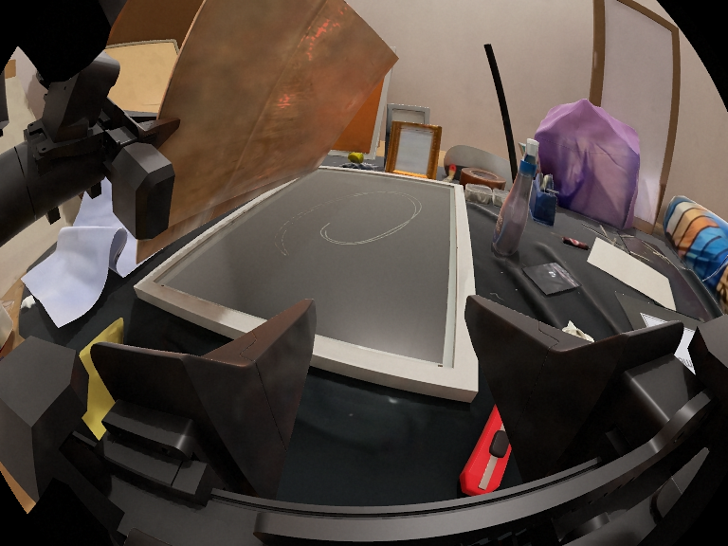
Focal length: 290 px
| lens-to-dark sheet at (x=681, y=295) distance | 0.378 metres |
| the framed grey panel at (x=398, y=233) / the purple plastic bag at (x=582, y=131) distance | 0.673 metres |
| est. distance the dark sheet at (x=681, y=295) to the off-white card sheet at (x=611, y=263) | 0.246 metres |
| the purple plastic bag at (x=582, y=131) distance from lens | 0.577 metres |
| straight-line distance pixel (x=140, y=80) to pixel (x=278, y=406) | 0.986 metres |
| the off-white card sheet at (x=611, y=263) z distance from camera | 0.463 metres |
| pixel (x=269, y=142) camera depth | 0.409 metres |
